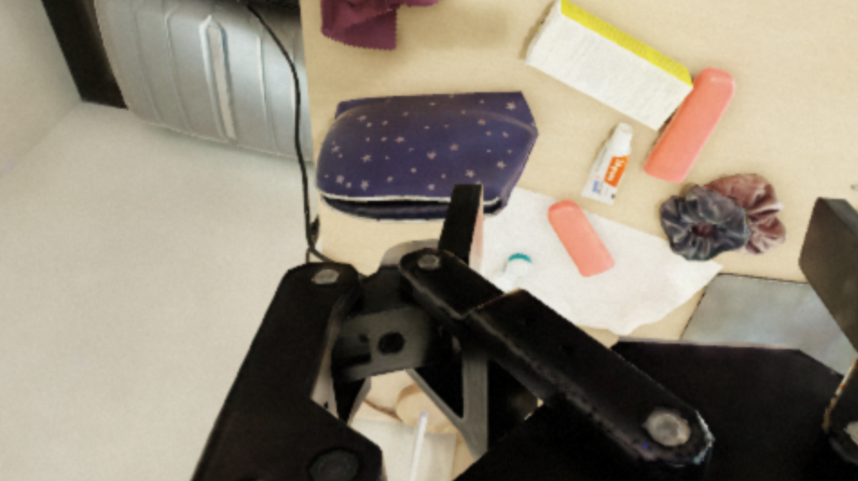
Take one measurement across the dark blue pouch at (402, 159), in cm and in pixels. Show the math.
Actual size: about 18.1 cm
Endpoints: (317, 163), (530, 154)
Apparent size = sqrt((530 - 317)^2 + (163 - 154)^2) = 213 px
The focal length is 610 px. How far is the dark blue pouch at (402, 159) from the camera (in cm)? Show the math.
Depth = focal length * actual size / apparent size = 610 * 18.1 / 213 = 51.8 cm
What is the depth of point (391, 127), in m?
0.52
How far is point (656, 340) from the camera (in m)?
0.10
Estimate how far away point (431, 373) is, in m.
0.12
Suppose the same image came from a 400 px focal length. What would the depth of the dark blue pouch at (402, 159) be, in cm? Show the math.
Depth = focal length * actual size / apparent size = 400 * 18.1 / 213 = 34.0 cm
